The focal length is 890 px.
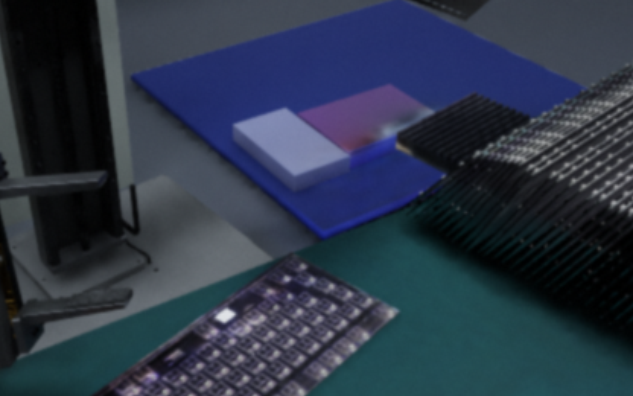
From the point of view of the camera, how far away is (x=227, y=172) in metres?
2.364

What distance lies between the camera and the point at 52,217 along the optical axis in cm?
139.4

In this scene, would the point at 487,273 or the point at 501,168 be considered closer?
the point at 501,168

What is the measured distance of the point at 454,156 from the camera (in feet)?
3.187

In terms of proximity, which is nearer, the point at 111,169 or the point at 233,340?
the point at 233,340

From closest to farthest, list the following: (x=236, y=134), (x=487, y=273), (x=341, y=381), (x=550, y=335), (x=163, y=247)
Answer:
(x=341, y=381) < (x=550, y=335) < (x=487, y=273) < (x=163, y=247) < (x=236, y=134)

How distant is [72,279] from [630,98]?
3.154ft

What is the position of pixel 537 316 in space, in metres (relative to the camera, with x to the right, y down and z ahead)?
(0.194, 0.103, 0.800)

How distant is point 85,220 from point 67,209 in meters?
0.035

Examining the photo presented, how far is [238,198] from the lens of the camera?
2267 mm

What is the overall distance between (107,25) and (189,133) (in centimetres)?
55.0

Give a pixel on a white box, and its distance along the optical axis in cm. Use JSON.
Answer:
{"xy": [274, 146], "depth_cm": 230.4}

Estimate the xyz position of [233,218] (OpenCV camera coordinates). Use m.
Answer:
(-0.204, 0.051, 2.197)

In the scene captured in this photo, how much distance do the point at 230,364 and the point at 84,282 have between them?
31.67 inches

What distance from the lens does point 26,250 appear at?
5.053 ft

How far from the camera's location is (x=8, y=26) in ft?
3.951

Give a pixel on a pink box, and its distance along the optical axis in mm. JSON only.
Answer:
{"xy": [368, 119], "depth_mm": 2426}

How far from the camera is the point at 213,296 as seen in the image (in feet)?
2.648

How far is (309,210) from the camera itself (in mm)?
2166
